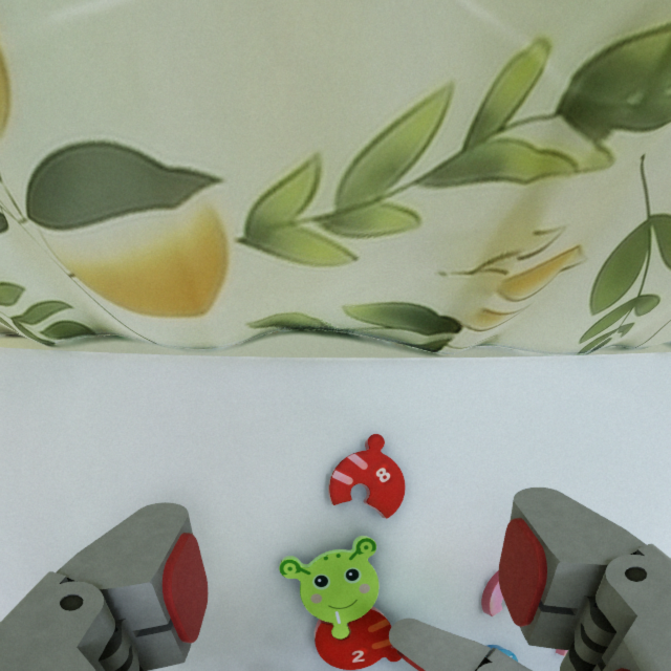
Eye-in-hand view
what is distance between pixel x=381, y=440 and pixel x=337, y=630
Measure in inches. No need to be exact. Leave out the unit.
5
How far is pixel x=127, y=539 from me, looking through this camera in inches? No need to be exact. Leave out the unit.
3
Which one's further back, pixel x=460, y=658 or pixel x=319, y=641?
pixel x=319, y=641
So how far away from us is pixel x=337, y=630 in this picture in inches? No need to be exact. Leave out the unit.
6
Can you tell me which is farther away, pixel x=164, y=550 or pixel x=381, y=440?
pixel x=381, y=440
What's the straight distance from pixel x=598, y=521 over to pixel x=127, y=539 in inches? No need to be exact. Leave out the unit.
5
